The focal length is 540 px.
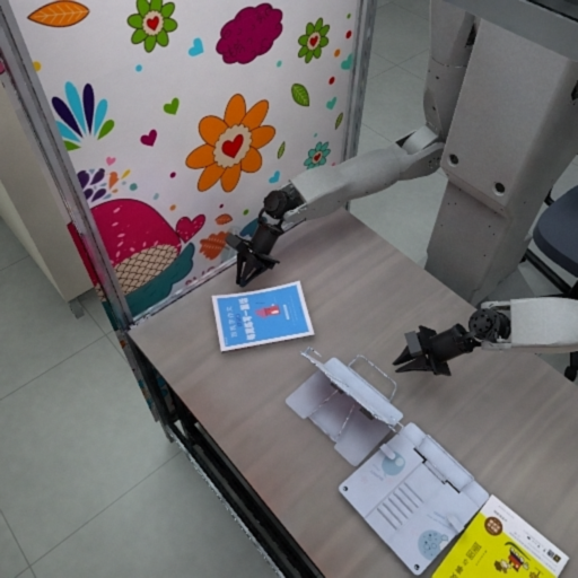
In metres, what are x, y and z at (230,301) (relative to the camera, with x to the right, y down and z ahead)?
(-0.144, 0.032, 1.342)

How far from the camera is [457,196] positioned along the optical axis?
1.31 m

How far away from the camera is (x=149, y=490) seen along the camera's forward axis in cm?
182.0

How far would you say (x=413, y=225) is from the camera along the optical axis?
2579mm

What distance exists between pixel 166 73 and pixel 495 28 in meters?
0.59

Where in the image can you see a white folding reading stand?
(393, 463)

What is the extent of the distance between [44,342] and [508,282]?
5.754 ft

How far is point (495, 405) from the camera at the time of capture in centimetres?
120.2

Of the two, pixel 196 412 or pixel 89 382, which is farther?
pixel 89 382

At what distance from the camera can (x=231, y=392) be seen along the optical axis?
121.8 centimetres

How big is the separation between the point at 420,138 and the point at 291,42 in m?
0.43

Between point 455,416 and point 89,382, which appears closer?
point 455,416

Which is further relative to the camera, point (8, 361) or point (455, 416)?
point (8, 361)

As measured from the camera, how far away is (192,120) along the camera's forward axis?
112.1 cm

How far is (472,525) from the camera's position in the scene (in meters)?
1.04

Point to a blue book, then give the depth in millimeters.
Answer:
(237, 326), 1303 millimeters

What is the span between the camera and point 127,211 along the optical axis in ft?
3.80

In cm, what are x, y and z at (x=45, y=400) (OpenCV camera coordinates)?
(-90.4, 41.3, 201.7)

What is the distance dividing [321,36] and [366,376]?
2.541ft
